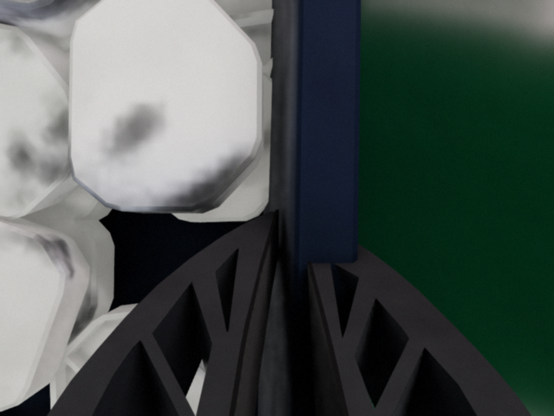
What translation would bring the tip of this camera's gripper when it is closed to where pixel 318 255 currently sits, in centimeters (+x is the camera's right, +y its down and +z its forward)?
(0.5, -0.2, -2.4)

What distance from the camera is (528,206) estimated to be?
0.191 m

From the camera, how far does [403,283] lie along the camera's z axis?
82mm

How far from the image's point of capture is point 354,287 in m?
0.085

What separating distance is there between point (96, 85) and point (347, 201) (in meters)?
0.056

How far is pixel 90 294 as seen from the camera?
137mm

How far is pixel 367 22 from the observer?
0.192 meters

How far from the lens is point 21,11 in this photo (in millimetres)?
106

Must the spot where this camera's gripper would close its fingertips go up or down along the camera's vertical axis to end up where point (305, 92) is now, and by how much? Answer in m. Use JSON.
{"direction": "up", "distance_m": 0.030}

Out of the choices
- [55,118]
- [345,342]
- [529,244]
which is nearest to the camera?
[345,342]

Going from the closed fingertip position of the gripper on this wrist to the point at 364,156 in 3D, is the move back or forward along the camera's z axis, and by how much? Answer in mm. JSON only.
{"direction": "forward", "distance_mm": 80}

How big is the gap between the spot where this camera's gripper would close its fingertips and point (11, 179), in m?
0.067

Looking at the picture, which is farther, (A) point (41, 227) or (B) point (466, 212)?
(B) point (466, 212)

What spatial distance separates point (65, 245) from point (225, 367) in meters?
0.080

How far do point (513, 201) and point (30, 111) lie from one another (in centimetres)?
16.3

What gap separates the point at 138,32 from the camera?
104mm

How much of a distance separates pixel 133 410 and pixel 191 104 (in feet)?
0.190

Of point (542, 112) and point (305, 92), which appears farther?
point (542, 112)

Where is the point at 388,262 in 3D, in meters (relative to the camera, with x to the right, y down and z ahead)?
(0.041, 0.020, 0.191)

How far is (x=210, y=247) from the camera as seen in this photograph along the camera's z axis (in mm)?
91

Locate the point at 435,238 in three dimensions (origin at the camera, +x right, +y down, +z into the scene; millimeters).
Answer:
(59, 11, 191)

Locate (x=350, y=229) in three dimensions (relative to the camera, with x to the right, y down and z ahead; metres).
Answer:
(0.013, 0.004, 0.087)

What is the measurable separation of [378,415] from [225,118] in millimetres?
64

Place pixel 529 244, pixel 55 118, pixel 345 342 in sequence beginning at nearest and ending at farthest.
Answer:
pixel 345 342, pixel 55 118, pixel 529 244

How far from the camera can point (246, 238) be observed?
94 millimetres

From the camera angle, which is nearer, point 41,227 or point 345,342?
point 345,342
